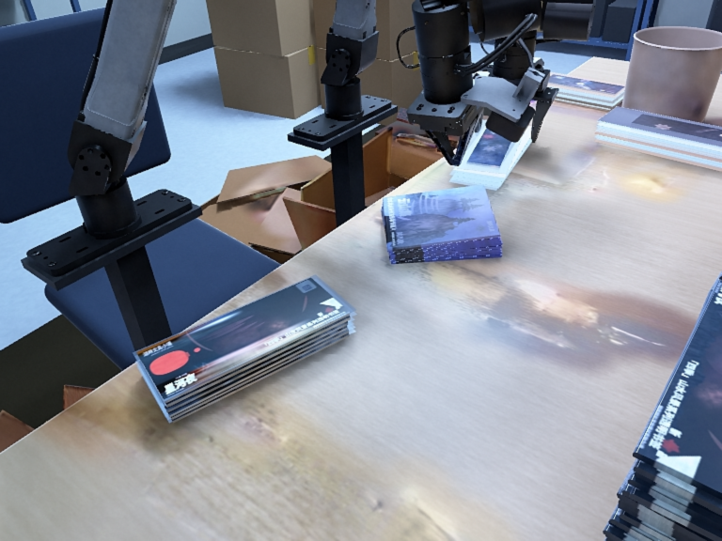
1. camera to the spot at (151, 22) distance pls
58.2 centimetres.
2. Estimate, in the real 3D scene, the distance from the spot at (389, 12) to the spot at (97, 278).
198.3 centimetres.
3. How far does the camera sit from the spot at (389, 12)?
263.3 centimetres.
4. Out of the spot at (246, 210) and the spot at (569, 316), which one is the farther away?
The spot at (246, 210).
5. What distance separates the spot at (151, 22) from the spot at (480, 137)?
51.5 centimetres.
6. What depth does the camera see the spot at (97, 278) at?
119.2 centimetres.
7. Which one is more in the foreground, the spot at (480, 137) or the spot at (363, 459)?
The spot at (363, 459).
